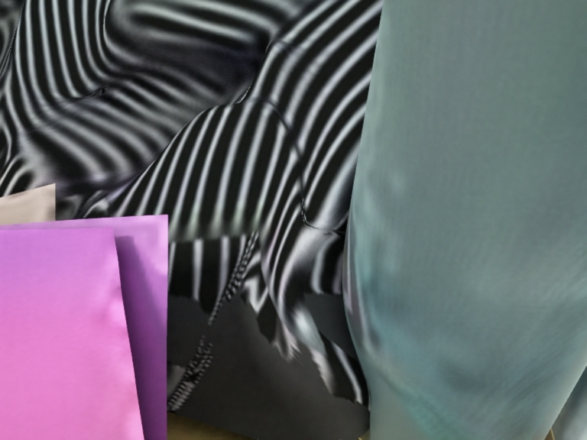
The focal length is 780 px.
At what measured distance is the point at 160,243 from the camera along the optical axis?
176 millimetres

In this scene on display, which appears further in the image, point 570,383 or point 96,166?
point 96,166

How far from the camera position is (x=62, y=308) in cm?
15.5

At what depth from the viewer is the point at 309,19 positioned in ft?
0.69

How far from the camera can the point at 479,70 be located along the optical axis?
12.4 centimetres

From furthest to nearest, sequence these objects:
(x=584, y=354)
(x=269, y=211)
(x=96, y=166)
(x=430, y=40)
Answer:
(x=96, y=166) → (x=269, y=211) → (x=584, y=354) → (x=430, y=40)

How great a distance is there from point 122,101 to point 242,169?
0.06 meters

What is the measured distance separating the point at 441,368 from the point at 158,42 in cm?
12.0

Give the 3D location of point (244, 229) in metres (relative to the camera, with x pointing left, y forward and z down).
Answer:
(0.013, 0.207, 0.003)

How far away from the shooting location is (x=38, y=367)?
145mm

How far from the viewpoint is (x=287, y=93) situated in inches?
8.12

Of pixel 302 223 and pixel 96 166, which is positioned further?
pixel 96 166

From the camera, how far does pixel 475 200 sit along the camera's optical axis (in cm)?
13.9

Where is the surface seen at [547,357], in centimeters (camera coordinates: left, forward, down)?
(-5.4, 16.7, 2.9)

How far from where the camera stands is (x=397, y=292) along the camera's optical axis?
0.17 meters

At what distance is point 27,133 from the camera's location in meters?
0.24

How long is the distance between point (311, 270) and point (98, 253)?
0.05m

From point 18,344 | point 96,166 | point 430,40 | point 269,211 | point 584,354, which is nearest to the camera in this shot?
point 430,40

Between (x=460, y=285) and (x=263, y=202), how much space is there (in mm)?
67

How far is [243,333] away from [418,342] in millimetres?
49

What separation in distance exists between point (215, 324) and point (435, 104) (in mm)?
96

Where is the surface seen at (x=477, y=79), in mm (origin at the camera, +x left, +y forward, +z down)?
(-29, 125, -22)

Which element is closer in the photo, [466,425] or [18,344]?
[18,344]
